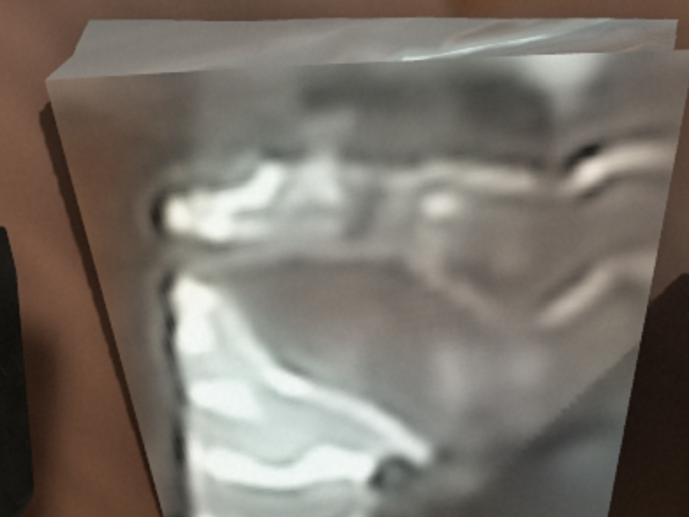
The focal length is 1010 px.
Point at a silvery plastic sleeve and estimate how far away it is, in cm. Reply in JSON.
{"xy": [434, 313], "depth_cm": 8.5}
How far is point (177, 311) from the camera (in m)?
0.086
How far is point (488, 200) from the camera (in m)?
0.081
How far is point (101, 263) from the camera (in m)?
0.084
